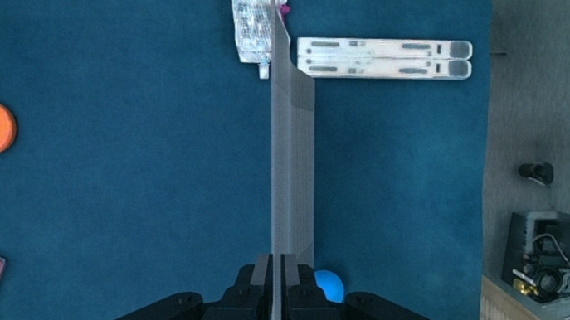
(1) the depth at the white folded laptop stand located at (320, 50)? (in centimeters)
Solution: 57.5 cm.
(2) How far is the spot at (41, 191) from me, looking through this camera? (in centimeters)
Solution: 60.9 cm.
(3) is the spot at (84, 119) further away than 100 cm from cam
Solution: No.
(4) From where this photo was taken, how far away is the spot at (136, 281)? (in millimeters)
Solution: 617 mm.
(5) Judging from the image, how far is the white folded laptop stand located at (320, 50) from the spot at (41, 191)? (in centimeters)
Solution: 52.9 cm.
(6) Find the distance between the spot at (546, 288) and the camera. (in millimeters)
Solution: 1224 mm.
